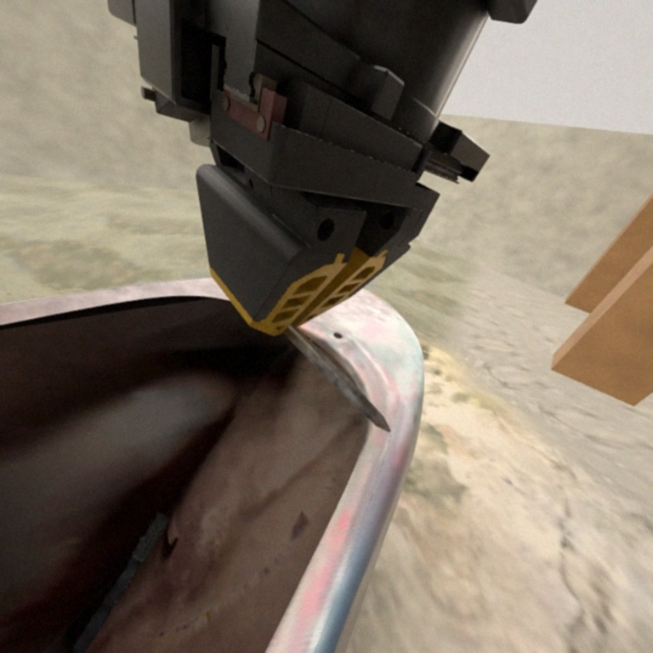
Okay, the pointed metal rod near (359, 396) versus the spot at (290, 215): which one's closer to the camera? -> the spot at (290, 215)
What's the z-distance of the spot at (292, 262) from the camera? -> 0.067 meters
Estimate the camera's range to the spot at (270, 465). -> 0.276 meters
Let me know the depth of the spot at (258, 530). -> 0.246 meters
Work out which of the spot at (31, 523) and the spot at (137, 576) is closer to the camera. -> the spot at (31, 523)
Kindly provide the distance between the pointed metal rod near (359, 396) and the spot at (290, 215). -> 0.072 meters
